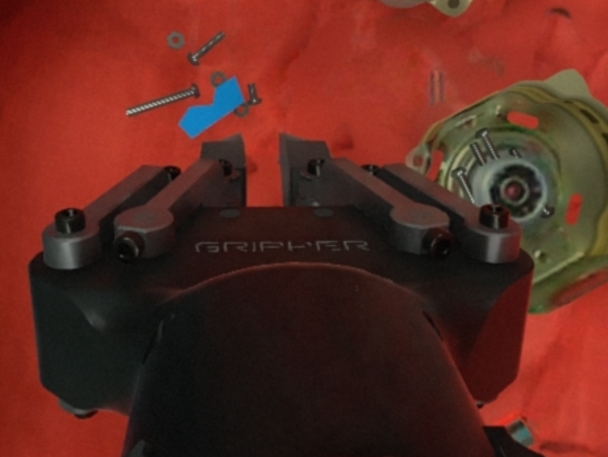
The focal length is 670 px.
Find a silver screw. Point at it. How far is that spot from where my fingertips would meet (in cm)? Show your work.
Where the fingertips would meet: at (258, 136), depth ~ 23.7 cm
Silver screw: at (173, 96), depth ~ 25.4 cm
Forward = object depth - fingertip depth = 25.4 - 23.7 = 1.7 cm
Right of the fingertips ~ -3.2 cm
Down from the fingertips ~ -1.5 cm
Straight-line distance = sqrt(forward**2 + right**2 + down**2) = sqrt(1.7**2 + (-3.2)**2 + (-1.5)**2) = 3.9 cm
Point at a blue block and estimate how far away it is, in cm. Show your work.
Pixel: (190, 124)
Opposite edges: (181, 128), (239, 88)
Span in the image = sqrt((239 - 181)**2 + (128 - 88)**2) = 70 px
Real span ~ 2.6 cm
Distance from the camera = focal length * real span / span in the image = 670 * 2.6 / 70 = 24.9 cm
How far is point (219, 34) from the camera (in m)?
0.255
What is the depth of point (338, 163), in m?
0.155
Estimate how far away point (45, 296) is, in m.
0.116
